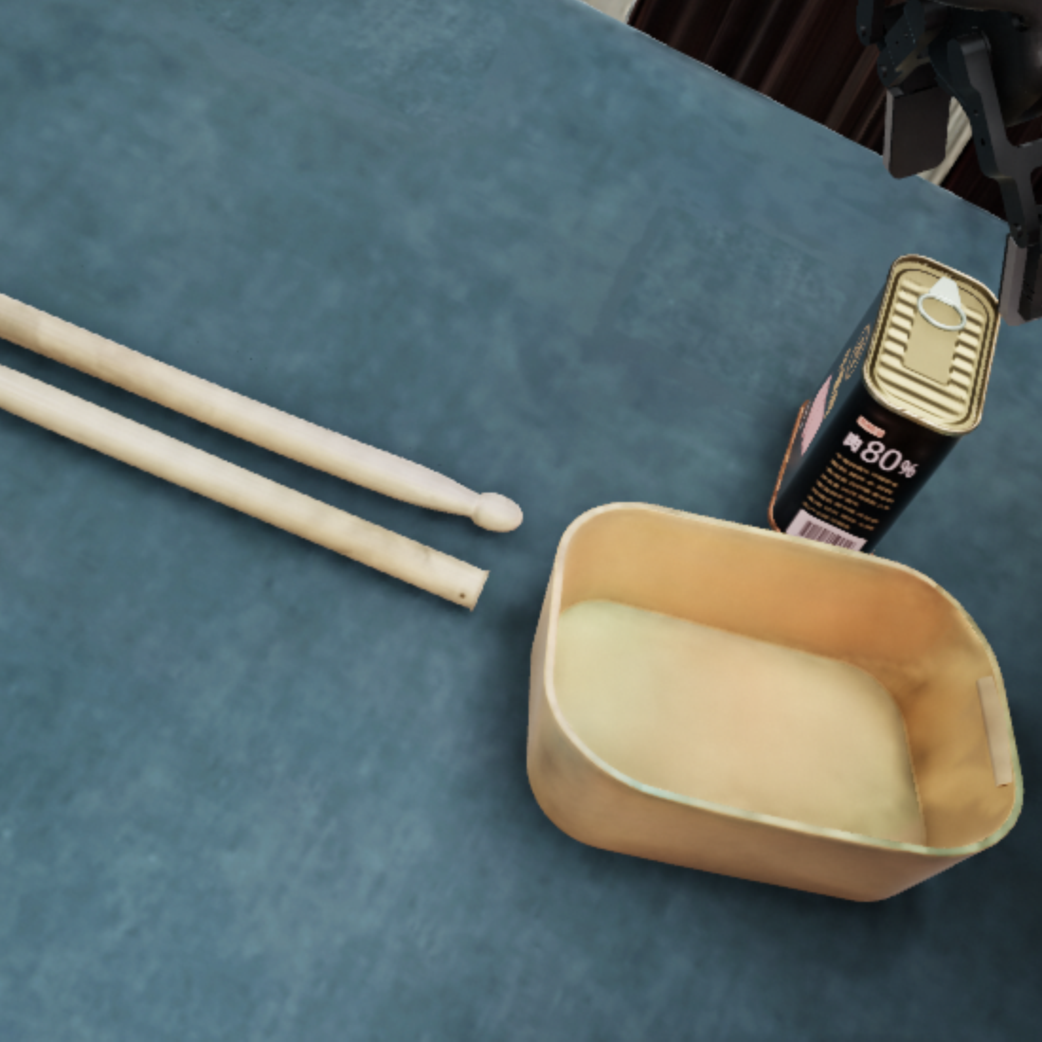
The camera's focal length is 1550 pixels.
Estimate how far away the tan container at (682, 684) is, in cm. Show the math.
Physical size: about 17.3 cm
Edges: (530, 655), (1018, 763)
Size in pixels = sqrt((1018 - 530)^2 + (763 - 655)^2) = 500 px
Distance = focal length * physical size / size in pixels = 1550 * 17.3 / 500 = 53.6 cm
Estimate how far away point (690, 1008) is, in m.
0.500
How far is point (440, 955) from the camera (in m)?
0.488
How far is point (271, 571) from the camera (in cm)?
56.2
